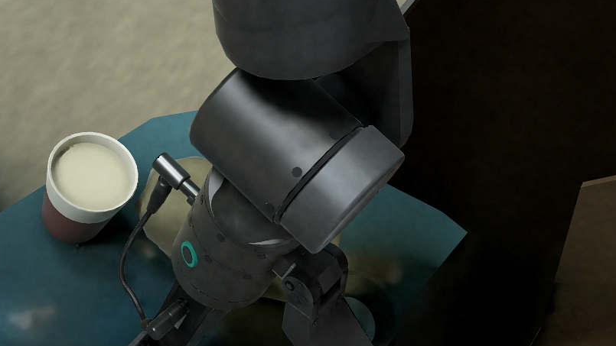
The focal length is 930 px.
Need the farther of the point at (233, 325) and the point at (430, 219) from the camera. Answer in JSON.
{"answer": "point at (430, 219)"}
Out of the point at (382, 24) and the point at (19, 247), which one is the farther away? Answer in JSON.
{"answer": "point at (19, 247)"}
How far do you reckon the point at (348, 127) is from the point at (298, 174) in mm? Answer in JSON.
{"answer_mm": 31}
distance from camera to the point at (348, 127) in mm? Answer in JSON.
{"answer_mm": 397}
